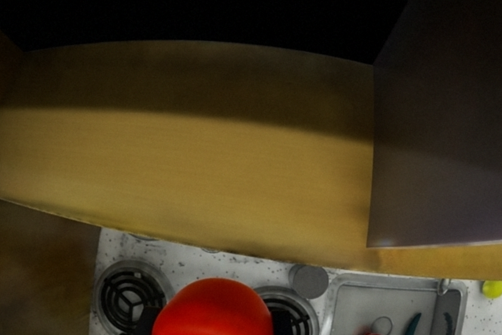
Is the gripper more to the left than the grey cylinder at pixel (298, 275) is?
Yes.
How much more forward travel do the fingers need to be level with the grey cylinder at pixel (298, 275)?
About 0.171 m.
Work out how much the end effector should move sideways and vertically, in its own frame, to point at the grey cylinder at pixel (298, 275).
0.063 m right; 0.136 m down.
